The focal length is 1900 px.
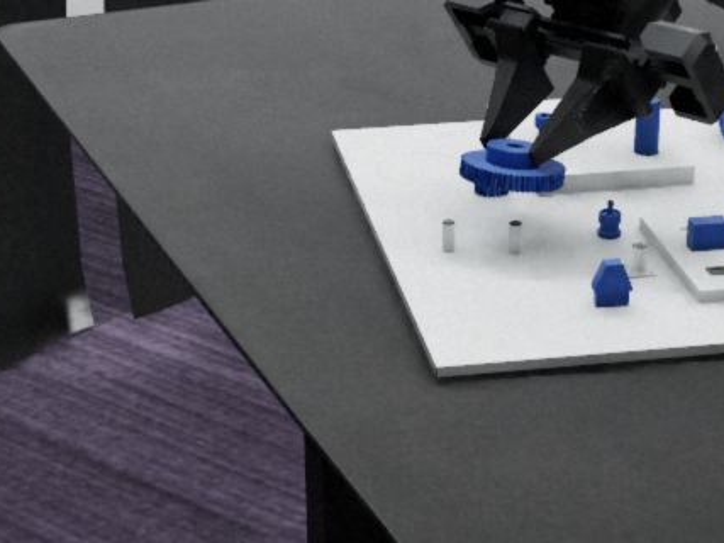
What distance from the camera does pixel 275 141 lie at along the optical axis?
1355 millimetres

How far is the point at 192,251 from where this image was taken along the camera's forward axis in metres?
1.173

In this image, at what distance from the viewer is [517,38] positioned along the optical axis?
3.760 ft

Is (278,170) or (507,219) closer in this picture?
(507,219)

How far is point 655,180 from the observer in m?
1.237

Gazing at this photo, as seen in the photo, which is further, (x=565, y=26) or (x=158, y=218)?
(x=158, y=218)

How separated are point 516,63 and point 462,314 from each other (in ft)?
0.578

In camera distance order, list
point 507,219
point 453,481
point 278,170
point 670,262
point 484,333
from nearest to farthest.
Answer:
1. point 453,481
2. point 484,333
3. point 670,262
4. point 507,219
5. point 278,170

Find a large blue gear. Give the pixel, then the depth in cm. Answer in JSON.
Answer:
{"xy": [507, 160], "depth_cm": 111.9}

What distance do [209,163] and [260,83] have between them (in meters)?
0.178

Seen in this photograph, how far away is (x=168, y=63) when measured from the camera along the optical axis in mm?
1528

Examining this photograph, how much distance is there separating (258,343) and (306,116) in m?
0.385

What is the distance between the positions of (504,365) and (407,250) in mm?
161

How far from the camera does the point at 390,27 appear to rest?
161.1cm

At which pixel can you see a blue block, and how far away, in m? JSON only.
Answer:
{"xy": [706, 233], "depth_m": 1.117}

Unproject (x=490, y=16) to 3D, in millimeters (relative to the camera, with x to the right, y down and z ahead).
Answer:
(81, -160, 1198)

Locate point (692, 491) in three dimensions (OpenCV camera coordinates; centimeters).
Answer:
(15.6, 10.4, 89.9)

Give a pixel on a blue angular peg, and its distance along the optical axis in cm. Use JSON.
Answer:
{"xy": [609, 285], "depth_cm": 106.3}

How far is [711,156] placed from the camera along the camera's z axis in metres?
1.291

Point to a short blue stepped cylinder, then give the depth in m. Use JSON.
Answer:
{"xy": [607, 218], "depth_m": 1.155}

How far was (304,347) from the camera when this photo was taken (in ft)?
3.438
